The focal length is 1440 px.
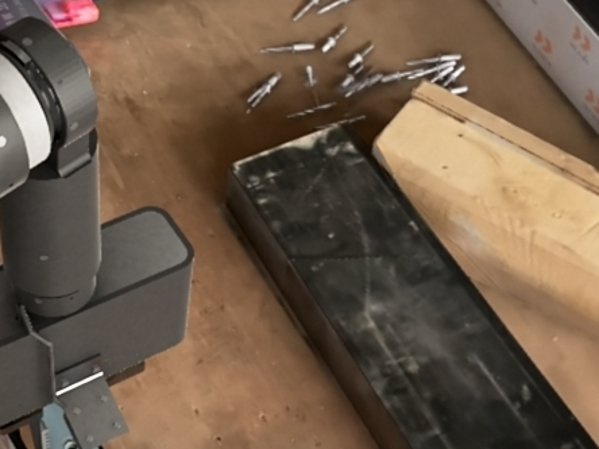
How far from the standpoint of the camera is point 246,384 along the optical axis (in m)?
0.95

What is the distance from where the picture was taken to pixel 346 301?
37.06 inches

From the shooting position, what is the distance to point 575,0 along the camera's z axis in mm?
1168

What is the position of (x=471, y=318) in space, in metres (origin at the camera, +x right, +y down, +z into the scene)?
(0.113, 0.062, 0.942)

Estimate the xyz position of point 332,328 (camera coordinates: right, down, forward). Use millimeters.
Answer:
(21, 67, 930)

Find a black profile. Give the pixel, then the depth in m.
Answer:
(587, 34), 1.099 m

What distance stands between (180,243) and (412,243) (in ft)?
0.88

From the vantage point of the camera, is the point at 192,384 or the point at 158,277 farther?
the point at 192,384

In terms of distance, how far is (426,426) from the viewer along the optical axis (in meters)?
0.89

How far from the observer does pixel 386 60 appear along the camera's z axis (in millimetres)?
1153

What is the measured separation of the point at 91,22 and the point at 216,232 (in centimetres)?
23.4

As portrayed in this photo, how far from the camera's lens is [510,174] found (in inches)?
39.82

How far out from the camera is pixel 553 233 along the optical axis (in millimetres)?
981

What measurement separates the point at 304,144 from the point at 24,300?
0.36 meters

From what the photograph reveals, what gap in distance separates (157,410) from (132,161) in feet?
0.71

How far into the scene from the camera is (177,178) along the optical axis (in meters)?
1.05
